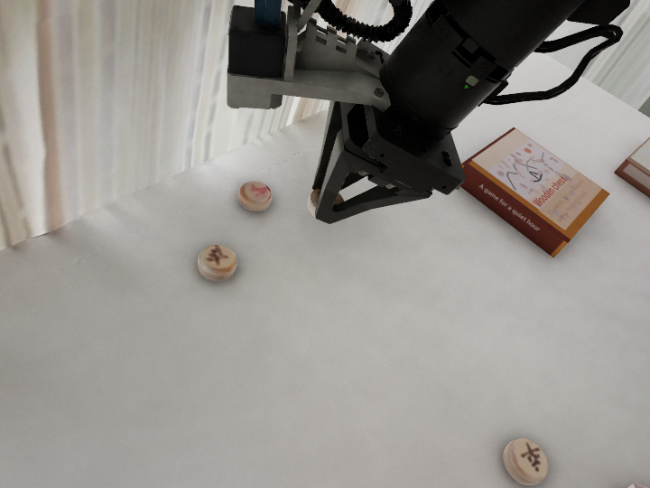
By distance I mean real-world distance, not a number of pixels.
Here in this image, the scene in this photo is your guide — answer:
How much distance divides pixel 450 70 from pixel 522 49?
35 millimetres

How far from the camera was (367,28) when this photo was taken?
293mm

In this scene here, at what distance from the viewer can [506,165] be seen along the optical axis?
1.611 ft

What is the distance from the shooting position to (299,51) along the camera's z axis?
270 millimetres

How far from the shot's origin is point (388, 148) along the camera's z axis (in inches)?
10.36

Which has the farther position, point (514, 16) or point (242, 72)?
point (242, 72)

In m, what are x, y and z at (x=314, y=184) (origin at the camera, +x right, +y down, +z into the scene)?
(-0.008, -0.043, 0.366)

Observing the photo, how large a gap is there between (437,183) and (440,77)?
0.189 feet

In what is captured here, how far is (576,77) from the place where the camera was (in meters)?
0.279

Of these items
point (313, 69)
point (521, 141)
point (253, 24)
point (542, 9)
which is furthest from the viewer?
point (521, 141)

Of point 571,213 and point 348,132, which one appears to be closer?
point 348,132

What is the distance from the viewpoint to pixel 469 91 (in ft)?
0.869

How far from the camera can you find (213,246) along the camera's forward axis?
0.358 meters

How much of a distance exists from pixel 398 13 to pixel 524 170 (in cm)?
27.7

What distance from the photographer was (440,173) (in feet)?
0.915

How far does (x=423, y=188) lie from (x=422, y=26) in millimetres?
86

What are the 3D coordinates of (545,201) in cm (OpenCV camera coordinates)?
(20.6, -4.0, 47.0)
